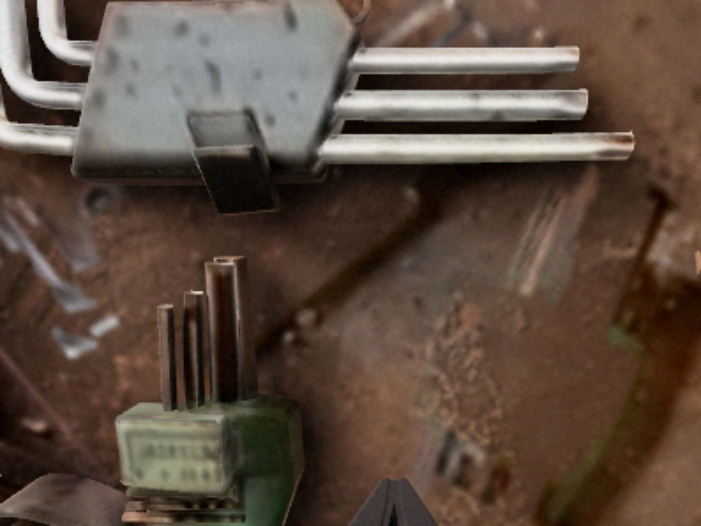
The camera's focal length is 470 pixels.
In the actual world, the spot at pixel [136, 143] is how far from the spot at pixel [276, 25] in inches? around 1.8 inches
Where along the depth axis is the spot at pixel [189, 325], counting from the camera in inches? around 4.8 inches
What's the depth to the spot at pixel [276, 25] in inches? around 4.9 inches
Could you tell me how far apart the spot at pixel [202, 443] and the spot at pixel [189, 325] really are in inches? around 1.2 inches
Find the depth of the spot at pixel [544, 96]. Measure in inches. around 4.6 inches
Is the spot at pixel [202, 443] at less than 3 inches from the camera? no
